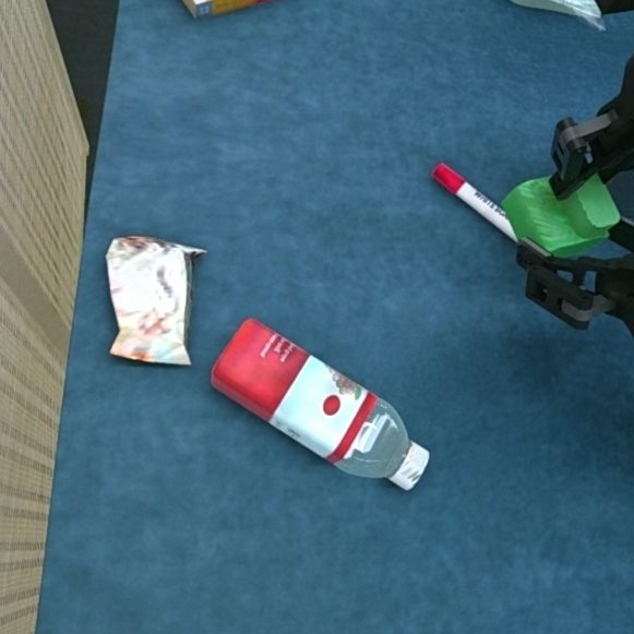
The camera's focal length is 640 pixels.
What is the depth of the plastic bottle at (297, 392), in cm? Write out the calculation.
Physical size: about 17.1 cm
Edges: (226, 347), (403, 461)
Size in the image = sqrt((403 - 226)^2 + (461 - 347)^2) = 211 px
Distance from the camera = focal length * physical size / size in the image = 640 * 17.1 / 211 = 51.9 cm
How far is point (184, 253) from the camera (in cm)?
59.0
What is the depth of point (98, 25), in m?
1.59
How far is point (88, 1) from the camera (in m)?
1.61
